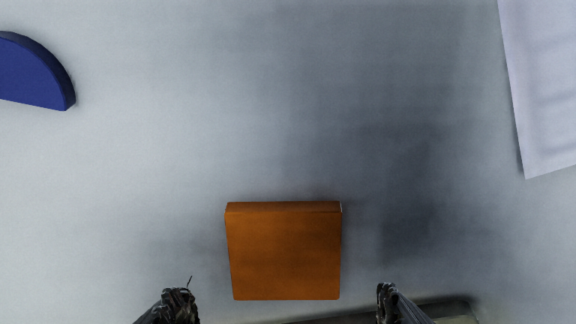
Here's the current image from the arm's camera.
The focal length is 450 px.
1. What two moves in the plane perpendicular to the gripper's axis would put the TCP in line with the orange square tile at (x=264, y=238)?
5 millimeters to the left and 11 millimeters up
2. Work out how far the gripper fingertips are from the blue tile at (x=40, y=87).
66 millimeters
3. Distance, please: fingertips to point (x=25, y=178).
65 millimeters
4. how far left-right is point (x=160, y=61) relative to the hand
24 millimeters to the left
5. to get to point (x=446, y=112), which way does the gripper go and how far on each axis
33 millimeters to the right, 40 millimeters up and 14 millimeters forward
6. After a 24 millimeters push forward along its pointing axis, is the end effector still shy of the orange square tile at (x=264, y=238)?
no
